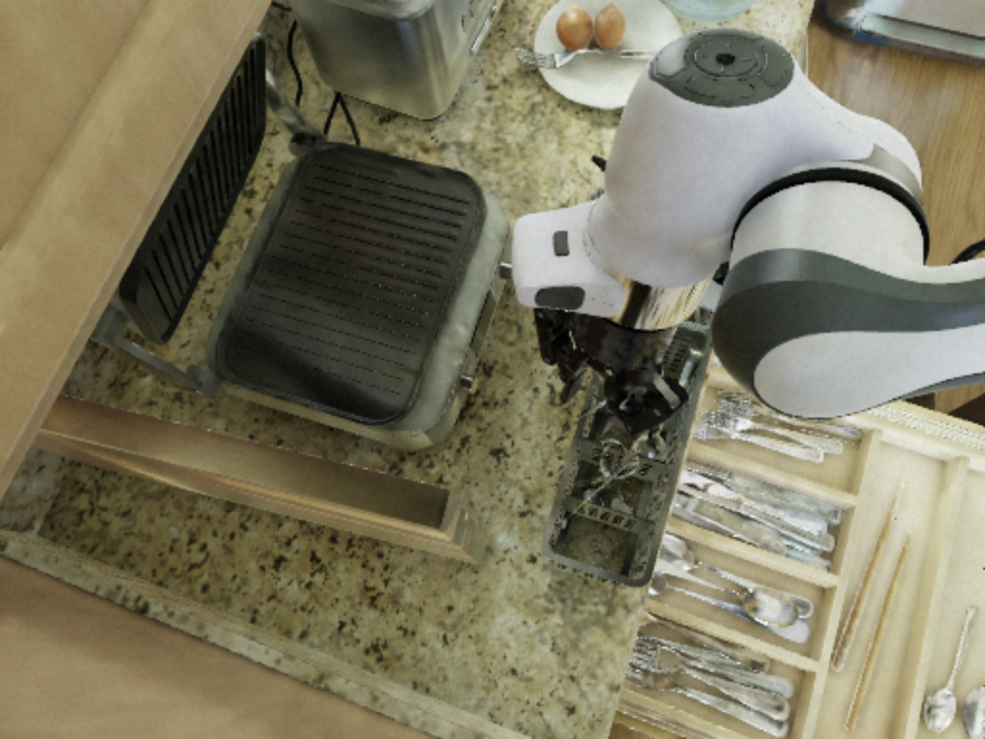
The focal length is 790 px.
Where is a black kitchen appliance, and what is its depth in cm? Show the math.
Pixel: (362, 243)
Edges: (260, 403), (396, 154)
Span in pixels = √((396 − 260)² + (403 − 154)²) = 284 px
Physical span ≈ 30.7 cm
Distance = focal length × physical span / span in pixels = 790 × 30.7 / 284 = 85.4 cm
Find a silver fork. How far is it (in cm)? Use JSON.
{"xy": [707, 657], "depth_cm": 86.9}
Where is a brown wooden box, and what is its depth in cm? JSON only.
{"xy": [216, 464], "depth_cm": 52.8}
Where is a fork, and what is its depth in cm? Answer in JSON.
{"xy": [747, 659], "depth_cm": 86.8}
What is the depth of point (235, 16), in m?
0.410
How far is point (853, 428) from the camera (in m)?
0.934
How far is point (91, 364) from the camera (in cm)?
85.4
